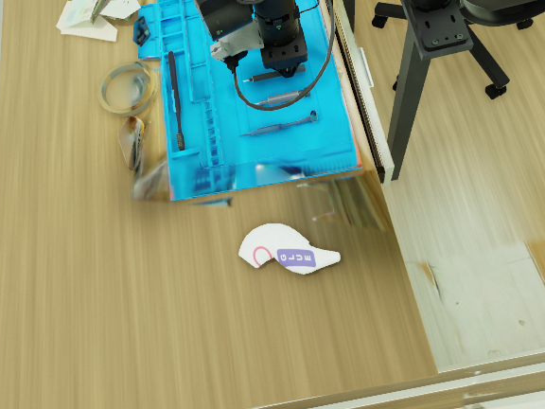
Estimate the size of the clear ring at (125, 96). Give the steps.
Real span: about 10.9 cm
Opposite edges: (106, 110), (149, 67)
Span in pixels = sqrt((149 - 106)^2 + (110 - 67)^2) = 61 px
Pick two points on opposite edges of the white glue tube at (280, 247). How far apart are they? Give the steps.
Real span: about 13.7 cm
Opposite edges: (242, 242), (335, 255)
Span in pixels = sqrt((335 - 242)^2 + (255 - 242)^2) = 94 px
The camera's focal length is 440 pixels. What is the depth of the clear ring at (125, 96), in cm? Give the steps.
Depth = focal length * real span / span in pixels = 440 * 10.9 / 61 = 78.6 cm
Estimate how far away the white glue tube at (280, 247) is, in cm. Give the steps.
Depth = focal length * real span / span in pixels = 440 * 13.7 / 94 = 64.1 cm
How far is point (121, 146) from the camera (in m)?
0.724
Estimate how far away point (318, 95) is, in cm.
72.1
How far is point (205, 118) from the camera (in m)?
0.735
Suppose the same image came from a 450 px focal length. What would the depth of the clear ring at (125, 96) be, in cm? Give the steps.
Depth = focal length * real span / span in pixels = 450 * 10.9 / 61 = 80.4 cm
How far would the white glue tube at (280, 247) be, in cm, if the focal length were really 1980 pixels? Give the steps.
Depth = focal length * real span / span in pixels = 1980 * 13.7 / 94 = 288.6 cm
